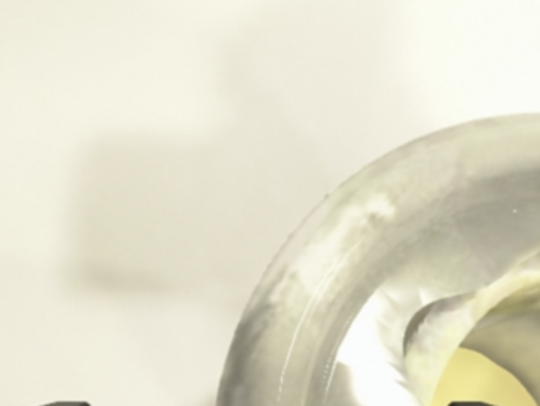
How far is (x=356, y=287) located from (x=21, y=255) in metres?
0.247

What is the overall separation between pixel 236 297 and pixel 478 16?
0.631 ft

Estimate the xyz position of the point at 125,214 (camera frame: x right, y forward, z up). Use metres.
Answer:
(-0.066, 0.331, -0.005)

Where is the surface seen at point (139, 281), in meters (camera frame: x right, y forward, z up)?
(-0.058, 0.320, -0.034)

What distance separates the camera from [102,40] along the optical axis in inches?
14.30

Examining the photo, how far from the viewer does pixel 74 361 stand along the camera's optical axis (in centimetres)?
30.8

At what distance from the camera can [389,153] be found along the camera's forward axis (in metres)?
0.109

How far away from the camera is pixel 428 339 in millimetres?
122

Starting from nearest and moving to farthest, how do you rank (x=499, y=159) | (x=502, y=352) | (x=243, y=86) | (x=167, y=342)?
(x=499, y=159), (x=502, y=352), (x=167, y=342), (x=243, y=86)

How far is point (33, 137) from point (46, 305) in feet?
0.271

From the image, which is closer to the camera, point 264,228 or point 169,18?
point 264,228

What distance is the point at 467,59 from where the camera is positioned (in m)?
0.357

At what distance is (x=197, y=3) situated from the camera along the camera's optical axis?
37.1 centimetres

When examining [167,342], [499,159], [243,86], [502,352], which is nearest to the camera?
[499,159]

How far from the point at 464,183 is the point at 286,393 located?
4.0 cm

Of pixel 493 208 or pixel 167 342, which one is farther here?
pixel 167 342

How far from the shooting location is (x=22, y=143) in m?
0.343

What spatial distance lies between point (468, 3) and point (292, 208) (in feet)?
0.486

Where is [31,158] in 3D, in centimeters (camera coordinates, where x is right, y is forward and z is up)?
(-11.3, 34.1, 2.1)

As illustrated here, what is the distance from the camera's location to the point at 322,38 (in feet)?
1.189

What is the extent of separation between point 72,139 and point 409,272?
26.2 cm

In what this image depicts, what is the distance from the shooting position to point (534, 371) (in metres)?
0.202

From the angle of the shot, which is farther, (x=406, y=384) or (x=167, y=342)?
(x=167, y=342)
